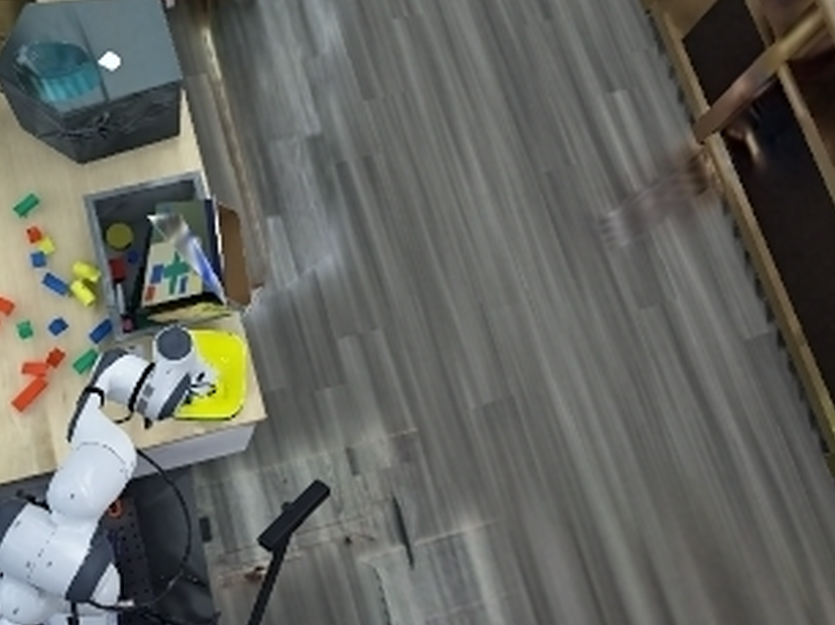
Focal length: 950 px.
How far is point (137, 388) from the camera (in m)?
1.794
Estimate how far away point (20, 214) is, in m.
2.305
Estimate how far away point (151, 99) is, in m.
2.195
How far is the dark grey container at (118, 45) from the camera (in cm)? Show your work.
Real size: about 41.3 cm
Opposite edges: (5, 98), (174, 50)
Size in the image = sqrt((174 - 5)^2 + (98 - 50)^2) = 176 px
Distance = focal length * real size / size in the image = 950 * 41.3 / 176 = 222.9 cm
